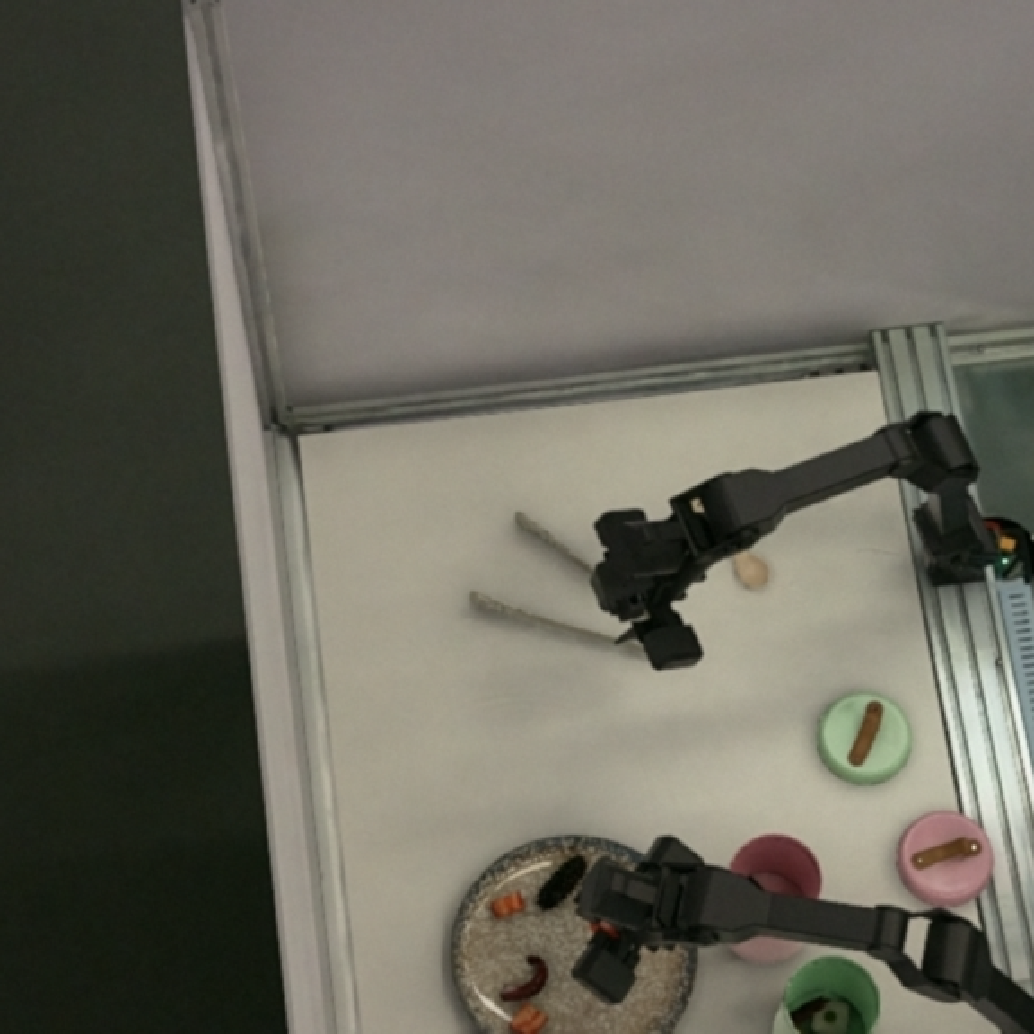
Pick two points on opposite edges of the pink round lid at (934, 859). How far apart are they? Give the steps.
Physical size ~ 11.1 cm
Edges: (896, 859), (994, 859)
Apparent size = 994 - 896 = 98 px
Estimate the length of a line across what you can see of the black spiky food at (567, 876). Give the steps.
Physical size ~ 7.6 cm
Edges: (541, 908), (585, 857)
Apparent size = sqrt((585 - 541)**2 + (908 - 857)**2) = 67 px
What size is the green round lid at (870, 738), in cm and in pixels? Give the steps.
Physical size ~ 11.1 cm
Edges: (814, 738), (911, 738)
Apparent size = 911 - 814 = 97 px
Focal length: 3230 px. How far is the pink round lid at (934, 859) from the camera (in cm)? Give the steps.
Distance = focal length * physical size / apparent size = 3230 * 11.1 / 98 = 365.8 cm
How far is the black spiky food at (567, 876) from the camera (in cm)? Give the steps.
Distance = focal length * physical size / apparent size = 3230 * 7.6 / 67 = 366.4 cm
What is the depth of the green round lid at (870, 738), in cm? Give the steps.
Distance = focal length * physical size / apparent size = 3230 * 11.1 / 97 = 369.6 cm
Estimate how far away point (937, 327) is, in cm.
394.6
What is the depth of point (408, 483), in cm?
383.4
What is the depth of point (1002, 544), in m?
3.85
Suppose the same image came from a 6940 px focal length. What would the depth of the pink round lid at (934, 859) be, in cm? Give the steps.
Distance = focal length * physical size / apparent size = 6940 * 11.1 / 98 = 786.1 cm
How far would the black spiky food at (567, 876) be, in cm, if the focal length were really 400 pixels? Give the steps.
Distance = focal length * physical size / apparent size = 400 * 7.6 / 67 = 45.4 cm
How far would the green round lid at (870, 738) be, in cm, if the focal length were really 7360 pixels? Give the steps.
Distance = focal length * physical size / apparent size = 7360 * 11.1 / 97 = 842.2 cm
